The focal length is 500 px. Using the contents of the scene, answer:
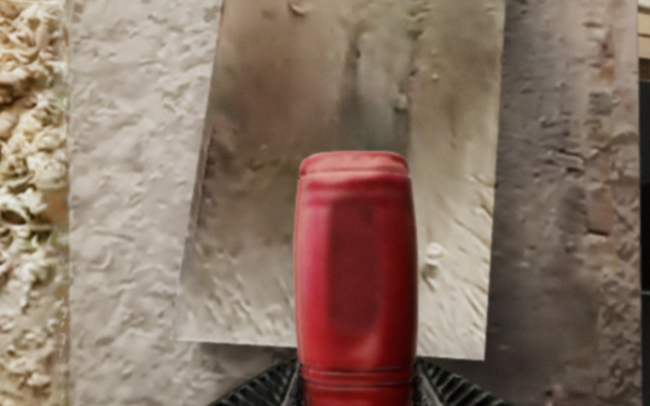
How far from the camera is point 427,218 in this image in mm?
197

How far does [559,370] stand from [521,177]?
0.087 m

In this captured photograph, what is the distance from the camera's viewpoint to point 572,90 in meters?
0.239

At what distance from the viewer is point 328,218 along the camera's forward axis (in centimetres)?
14.2

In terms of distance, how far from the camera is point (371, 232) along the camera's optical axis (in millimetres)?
141

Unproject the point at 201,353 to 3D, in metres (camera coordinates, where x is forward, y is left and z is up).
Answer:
(0.222, 0.055, -0.066)

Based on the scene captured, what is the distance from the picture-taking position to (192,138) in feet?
0.777

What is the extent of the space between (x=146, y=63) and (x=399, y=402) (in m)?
0.193

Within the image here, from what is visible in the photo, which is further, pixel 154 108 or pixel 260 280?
pixel 154 108

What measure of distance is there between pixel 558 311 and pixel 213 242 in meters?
0.154

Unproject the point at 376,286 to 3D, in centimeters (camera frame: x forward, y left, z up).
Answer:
(13.9, -1.4, -2.3)

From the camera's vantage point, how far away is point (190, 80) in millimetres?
241

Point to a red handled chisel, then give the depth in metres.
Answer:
(360,363), 0.136 metres

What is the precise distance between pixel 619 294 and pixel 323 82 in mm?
161

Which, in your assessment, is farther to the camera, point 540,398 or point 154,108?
point 154,108

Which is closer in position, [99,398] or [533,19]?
[99,398]

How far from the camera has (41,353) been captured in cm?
22.2

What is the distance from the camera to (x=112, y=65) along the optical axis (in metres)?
0.242
